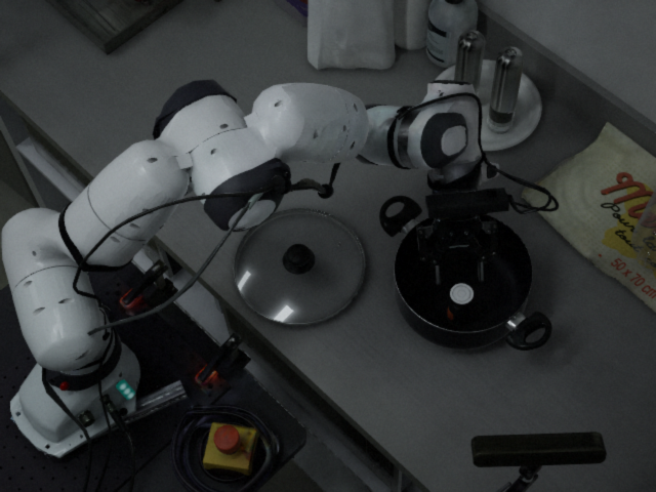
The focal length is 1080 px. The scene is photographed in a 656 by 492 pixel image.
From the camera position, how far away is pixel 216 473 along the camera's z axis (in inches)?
70.29

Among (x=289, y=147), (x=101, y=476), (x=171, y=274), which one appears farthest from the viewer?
(x=171, y=274)

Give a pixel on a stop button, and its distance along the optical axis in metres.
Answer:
(224,442), 1.716 metres

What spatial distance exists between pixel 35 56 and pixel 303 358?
35.96 inches

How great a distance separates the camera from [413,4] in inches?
84.56

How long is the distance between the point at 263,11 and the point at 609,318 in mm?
987

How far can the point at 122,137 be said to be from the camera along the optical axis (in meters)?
2.19

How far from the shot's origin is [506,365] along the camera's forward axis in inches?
75.40

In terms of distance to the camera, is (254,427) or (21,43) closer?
(254,427)

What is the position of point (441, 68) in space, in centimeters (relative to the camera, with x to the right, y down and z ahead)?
(23.5, -36.9, 224.8)

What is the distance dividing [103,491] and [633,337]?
959 millimetres

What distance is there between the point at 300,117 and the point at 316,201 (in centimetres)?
68.6

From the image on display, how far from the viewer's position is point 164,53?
229.5cm

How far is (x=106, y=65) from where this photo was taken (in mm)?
2285

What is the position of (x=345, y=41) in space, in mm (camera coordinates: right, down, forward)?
(36, -407, 2153)

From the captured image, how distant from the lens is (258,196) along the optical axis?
137.7cm

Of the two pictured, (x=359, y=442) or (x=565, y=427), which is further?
(x=359, y=442)

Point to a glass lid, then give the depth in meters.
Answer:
(298,274), 1.984 meters

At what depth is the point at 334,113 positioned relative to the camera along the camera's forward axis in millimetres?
1457
